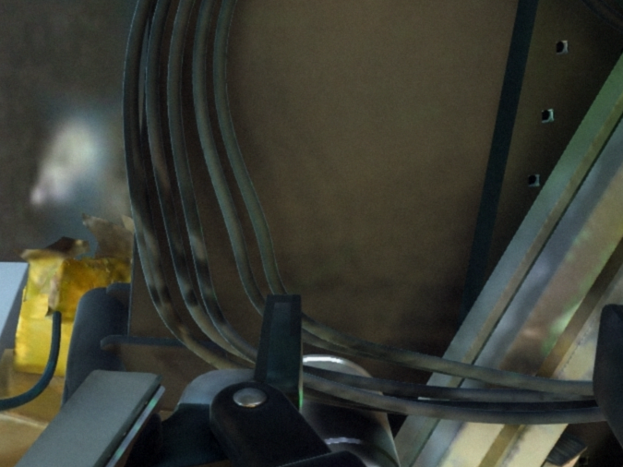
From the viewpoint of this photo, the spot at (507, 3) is 0.31 meters away.
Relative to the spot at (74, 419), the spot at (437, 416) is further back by 0.18 meters.
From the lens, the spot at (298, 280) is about 0.33 meters away.
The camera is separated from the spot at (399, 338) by 0.35 meters.
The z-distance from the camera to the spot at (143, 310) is 0.33 meters.
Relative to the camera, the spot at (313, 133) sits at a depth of 0.31 meters.
